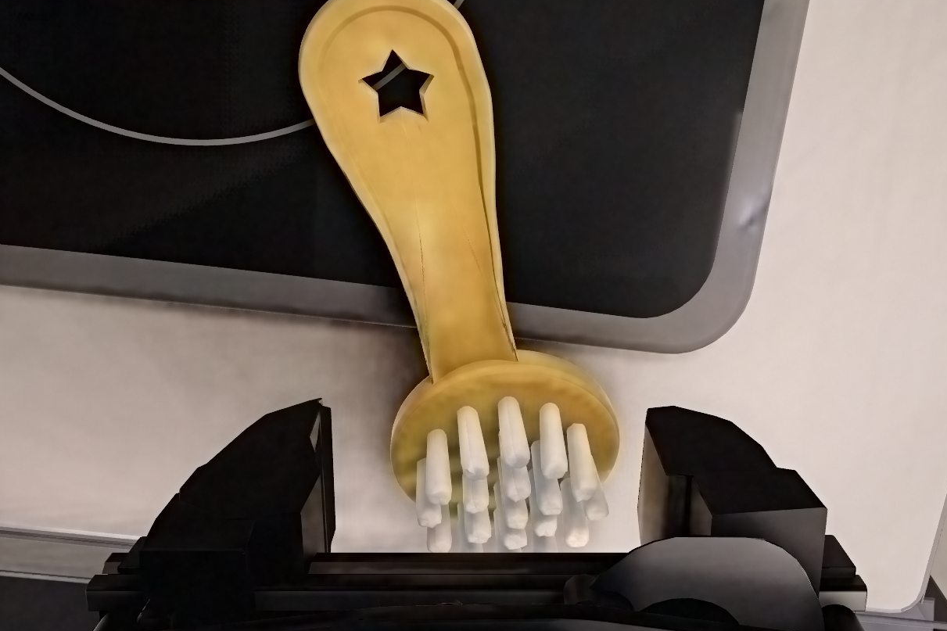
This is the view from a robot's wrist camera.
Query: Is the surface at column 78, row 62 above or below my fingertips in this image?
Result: above
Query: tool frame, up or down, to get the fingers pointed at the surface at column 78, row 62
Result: up
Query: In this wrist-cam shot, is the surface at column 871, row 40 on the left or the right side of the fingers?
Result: right
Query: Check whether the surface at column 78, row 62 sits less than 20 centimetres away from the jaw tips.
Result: yep
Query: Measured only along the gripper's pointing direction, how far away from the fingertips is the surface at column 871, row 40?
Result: 1.8 centimetres
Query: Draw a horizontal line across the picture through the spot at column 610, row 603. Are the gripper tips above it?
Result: yep
